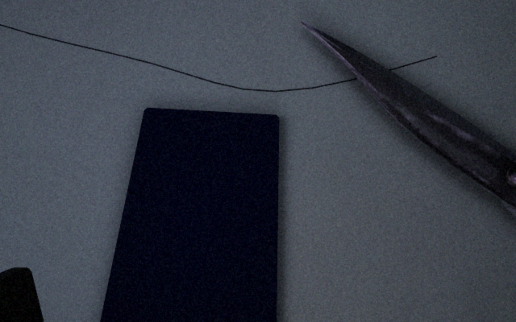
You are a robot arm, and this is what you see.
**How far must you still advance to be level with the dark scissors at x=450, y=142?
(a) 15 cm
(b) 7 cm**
a

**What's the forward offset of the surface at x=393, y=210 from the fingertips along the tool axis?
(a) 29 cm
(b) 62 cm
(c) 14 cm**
c

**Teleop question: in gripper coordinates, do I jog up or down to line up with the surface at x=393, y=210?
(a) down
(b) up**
a

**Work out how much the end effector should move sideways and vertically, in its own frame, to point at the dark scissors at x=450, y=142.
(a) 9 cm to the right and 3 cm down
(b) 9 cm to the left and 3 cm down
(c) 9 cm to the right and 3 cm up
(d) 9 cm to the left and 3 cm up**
a

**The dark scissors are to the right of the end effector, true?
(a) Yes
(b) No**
a

